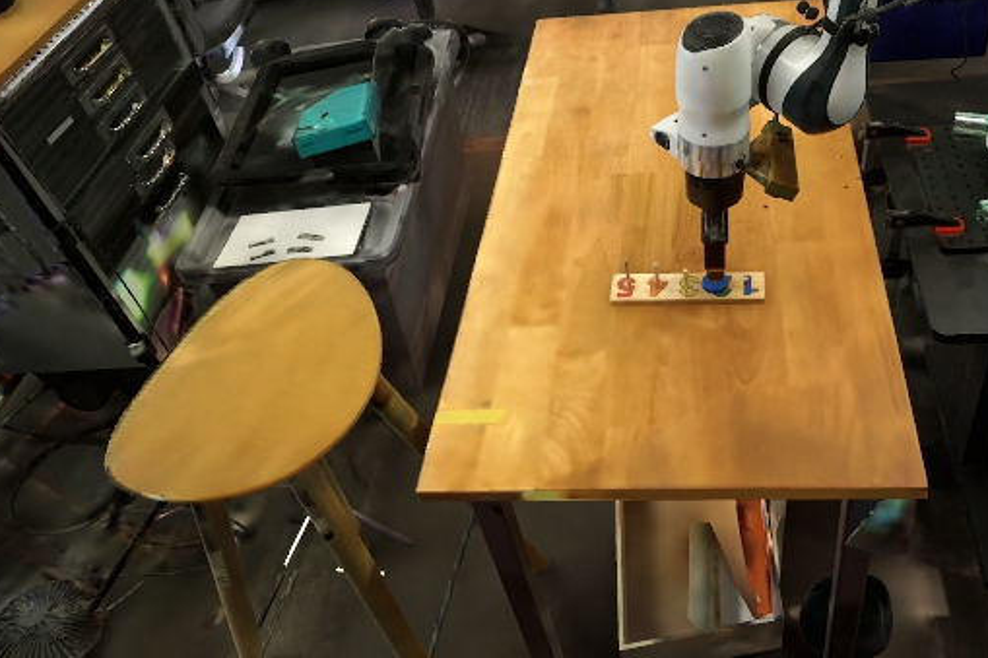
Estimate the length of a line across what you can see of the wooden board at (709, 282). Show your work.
Actual size ≈ 21.6 cm
Edge pixels: (611, 282), (764, 282)
Size in the image = 764 - 611 = 153 px
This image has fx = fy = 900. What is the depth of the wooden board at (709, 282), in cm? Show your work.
Depth = focal length * actual size / size in the image = 900 * 21.6 / 153 = 127.1 cm
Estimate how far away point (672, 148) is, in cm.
111.3
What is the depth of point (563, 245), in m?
1.39
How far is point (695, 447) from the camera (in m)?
1.09
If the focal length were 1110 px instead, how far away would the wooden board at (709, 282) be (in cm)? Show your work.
Depth = focal length * actual size / size in the image = 1110 * 21.6 / 153 = 156.7 cm
